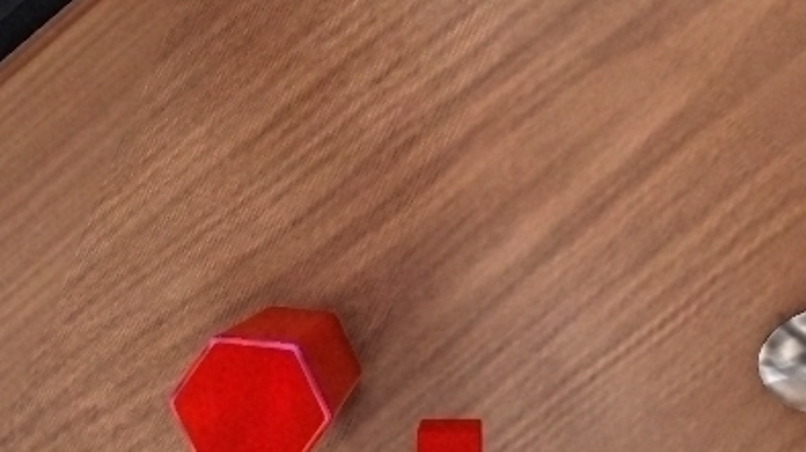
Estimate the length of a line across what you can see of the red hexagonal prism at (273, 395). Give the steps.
Physical size ≈ 3.6 cm
Edge pixels: (204, 346), (323, 431)
Size in the image = √((323 - 204)² + (431 - 346)²) = 146 px
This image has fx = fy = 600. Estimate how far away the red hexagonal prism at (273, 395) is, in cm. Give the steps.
Distance from the camera = focal length × physical size / size in the image = 600 × 3.6 / 146 = 14.8 cm
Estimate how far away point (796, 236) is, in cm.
19.1
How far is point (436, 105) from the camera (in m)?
0.186
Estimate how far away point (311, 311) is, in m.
0.187
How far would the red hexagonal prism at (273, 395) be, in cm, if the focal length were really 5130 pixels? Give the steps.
Distance from the camera = focal length × physical size / size in the image = 5130 × 3.6 / 146 = 126.5 cm
